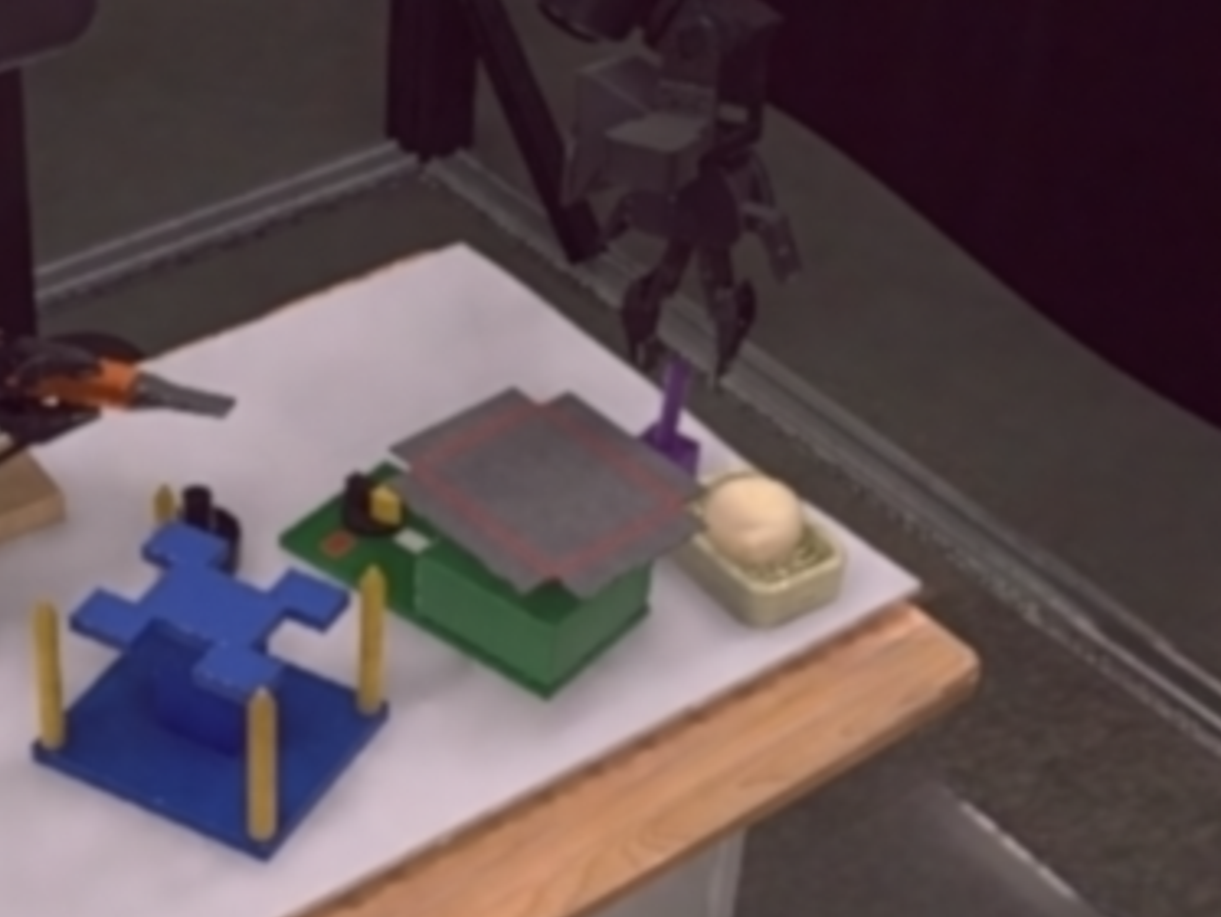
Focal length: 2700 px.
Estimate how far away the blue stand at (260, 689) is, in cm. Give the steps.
Physical size ≈ 20.4 cm
Edge pixels: (77, 609), (373, 739)
Apparent size = √((373 - 77)² + (739 - 609)²) = 323 px
Depth = focal length × physical size / apparent size = 2700 × 20.4 / 323 = 170.5 cm
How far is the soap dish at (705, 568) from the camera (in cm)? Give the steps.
Physical size ≈ 9.8 cm
Edge pixels: (704, 589), (847, 554)
Apparent size = √((847 - 704)² + (589 - 554)²) = 147 px
Depth = focal length × physical size / apparent size = 2700 × 9.8 / 147 = 180.0 cm
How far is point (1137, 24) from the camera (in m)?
2.915
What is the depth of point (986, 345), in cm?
312.5
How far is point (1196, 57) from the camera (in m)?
2.846
